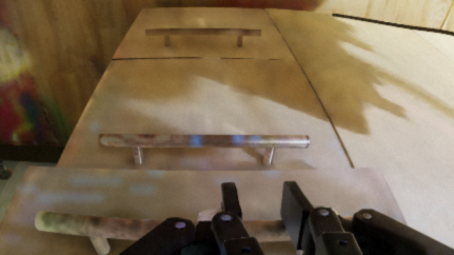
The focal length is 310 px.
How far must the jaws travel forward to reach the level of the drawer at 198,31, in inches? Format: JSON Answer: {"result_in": 14.6}
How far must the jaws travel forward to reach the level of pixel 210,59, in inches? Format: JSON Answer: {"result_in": 13.2}
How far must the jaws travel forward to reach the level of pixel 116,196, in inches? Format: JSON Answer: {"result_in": 1.7}
